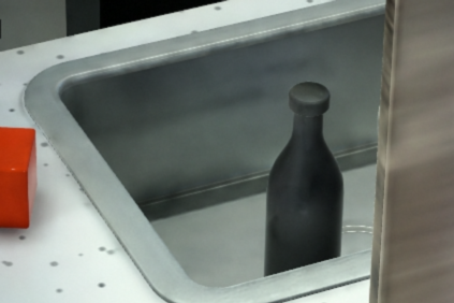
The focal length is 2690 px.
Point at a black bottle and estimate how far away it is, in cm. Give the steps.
Position in the image: (310, 227)
Endpoints: (268, 178), (343, 181)
Span in the image = √((343 - 268)² + (181 - 178)²) = 75 px
True span ≈ 3.1 cm
Distance from the camera = focal length · true span / span in the image = 2690 · 3.1 / 75 = 111.2 cm
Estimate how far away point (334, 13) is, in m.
1.20
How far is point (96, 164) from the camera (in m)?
1.10
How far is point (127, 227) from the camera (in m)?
1.06
